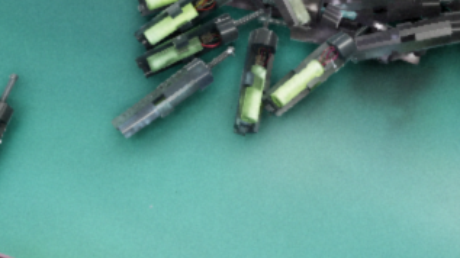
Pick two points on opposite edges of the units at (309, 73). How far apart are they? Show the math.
True span ≈ 10.0 cm
Edges: (264, 111), (352, 39)
Apparent span = √((352 - 264)² + (111 - 39)²) = 114 px
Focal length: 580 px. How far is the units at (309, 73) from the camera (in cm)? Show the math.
Depth = focal length · true span / apparent span = 580 · 10.0 / 114 = 50.9 cm
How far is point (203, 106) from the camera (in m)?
0.531
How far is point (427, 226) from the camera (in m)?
0.472
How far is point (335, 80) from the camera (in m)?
0.530
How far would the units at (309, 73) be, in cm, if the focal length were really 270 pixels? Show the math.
Depth = focal length · true span / apparent span = 270 · 10.0 / 114 = 23.7 cm
